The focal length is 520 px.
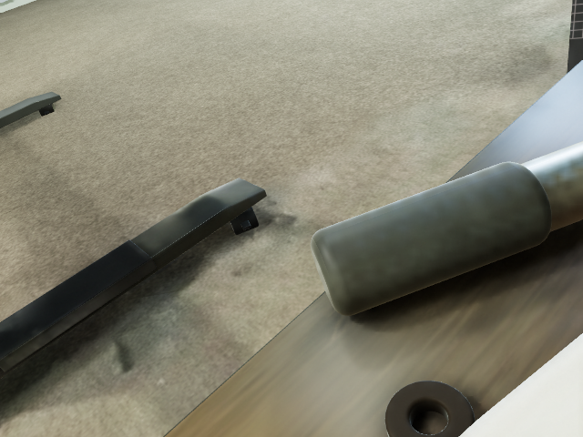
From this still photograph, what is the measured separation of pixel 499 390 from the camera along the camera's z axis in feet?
0.429

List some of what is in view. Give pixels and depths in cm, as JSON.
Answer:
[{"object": "dark gray cylindrical handle", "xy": [393, 247], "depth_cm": 14.8}]

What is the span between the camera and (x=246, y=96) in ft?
4.241

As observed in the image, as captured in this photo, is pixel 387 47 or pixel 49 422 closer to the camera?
pixel 49 422

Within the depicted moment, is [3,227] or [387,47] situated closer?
[3,227]

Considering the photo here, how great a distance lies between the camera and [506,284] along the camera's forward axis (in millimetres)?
158

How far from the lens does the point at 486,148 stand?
8.67 inches

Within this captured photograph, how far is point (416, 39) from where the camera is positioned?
1307 millimetres

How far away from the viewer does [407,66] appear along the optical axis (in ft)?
3.883

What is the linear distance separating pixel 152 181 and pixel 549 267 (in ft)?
3.214

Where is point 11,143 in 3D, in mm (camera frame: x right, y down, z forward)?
(-785, -211, 1463)

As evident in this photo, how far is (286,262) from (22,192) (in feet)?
2.453

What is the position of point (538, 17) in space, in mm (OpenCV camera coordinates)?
(587, -477, 1239)

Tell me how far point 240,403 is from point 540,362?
8.2cm

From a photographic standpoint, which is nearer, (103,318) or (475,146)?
(103,318)

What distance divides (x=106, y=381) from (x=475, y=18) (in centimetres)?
120.7

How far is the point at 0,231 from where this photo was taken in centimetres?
106.4

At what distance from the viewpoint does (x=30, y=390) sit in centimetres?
69.3
